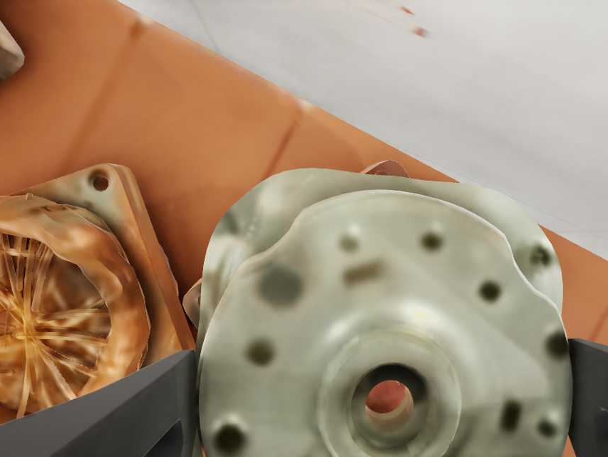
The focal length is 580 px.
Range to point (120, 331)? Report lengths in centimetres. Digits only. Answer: 15.1
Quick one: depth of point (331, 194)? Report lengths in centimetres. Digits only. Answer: 12.5
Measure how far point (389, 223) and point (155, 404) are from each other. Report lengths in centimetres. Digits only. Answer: 5.0
